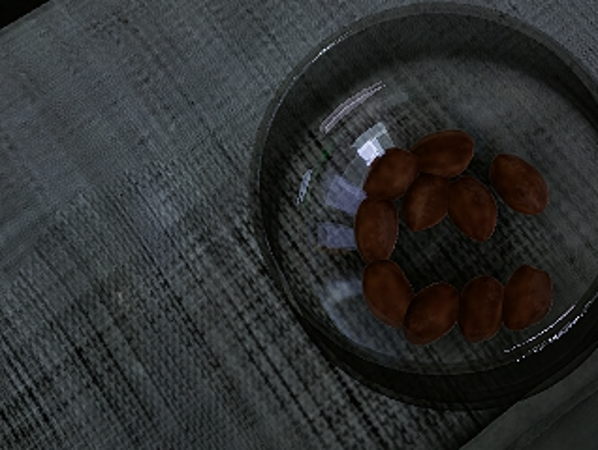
In camera coordinates, the almond near [377, 279] has a depth of 25.3 cm.
The distance between the lens and the clear glass cup near [489, 102] is 24.4 cm.
The distance separating the almond near [377, 279] and the clear glass cup near [489, 102] is roughly 6.1 cm.
The camera sees point [59, 93] at a depth of 28.9 cm.
The picture puts point [98, 290] at a depth of 28.5 cm.
Along the camera's viewing axis, point [83, 42] is 29.1 cm out.
